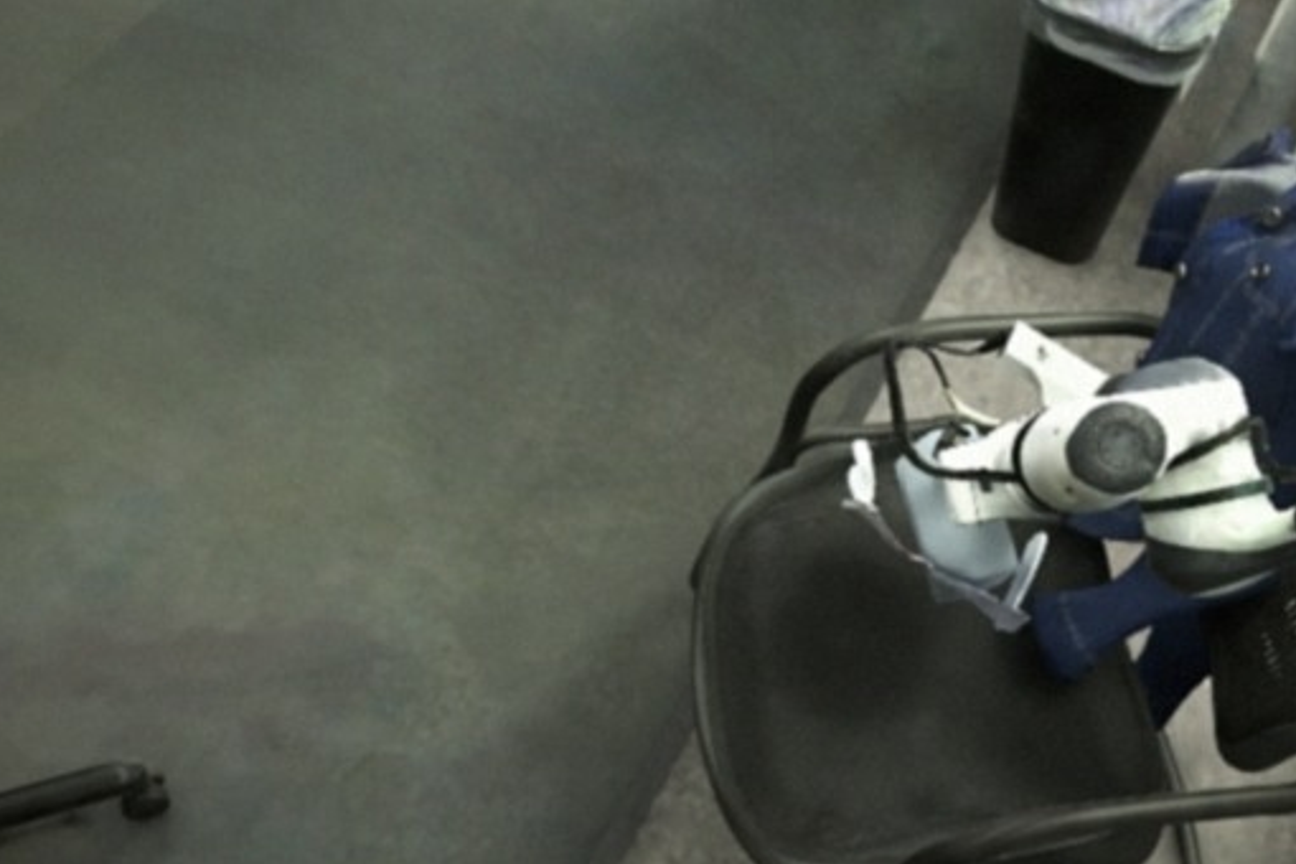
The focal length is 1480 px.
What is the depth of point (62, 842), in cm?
181.0
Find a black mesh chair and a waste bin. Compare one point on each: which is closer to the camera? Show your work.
Black mesh chair: at (905, 789), depth ~ 145.8 cm
Waste bin: at (1104, 69), depth ~ 216.3 cm
Compare the depths: 145.8 < 216.3
Closer: black mesh chair
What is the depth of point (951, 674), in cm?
156.0
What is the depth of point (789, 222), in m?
2.52
